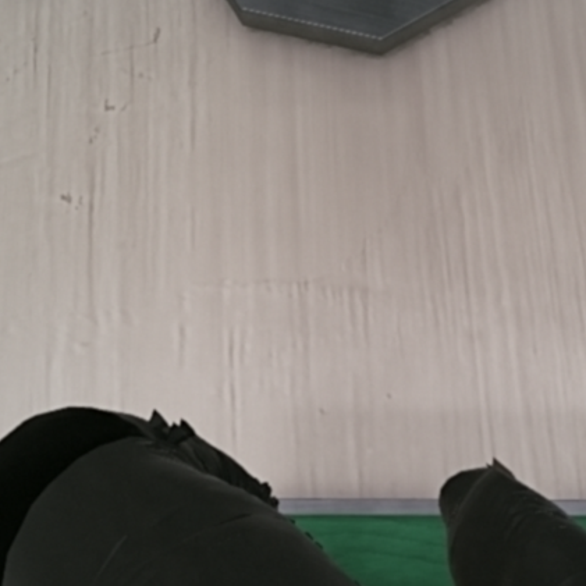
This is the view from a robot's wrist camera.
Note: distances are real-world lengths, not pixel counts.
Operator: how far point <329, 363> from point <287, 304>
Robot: Roughly 1.1 in
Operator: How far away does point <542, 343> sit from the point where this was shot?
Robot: Roughly 13.6 in
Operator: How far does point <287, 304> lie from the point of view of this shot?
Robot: Roughly 13.9 in
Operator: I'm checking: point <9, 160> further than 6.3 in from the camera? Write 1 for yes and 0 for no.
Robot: 1
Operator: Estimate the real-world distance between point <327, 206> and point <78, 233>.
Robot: Roughly 3.7 in
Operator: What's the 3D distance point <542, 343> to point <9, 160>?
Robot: Roughly 8.4 in
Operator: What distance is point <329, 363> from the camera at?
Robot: Roughly 13.7 in
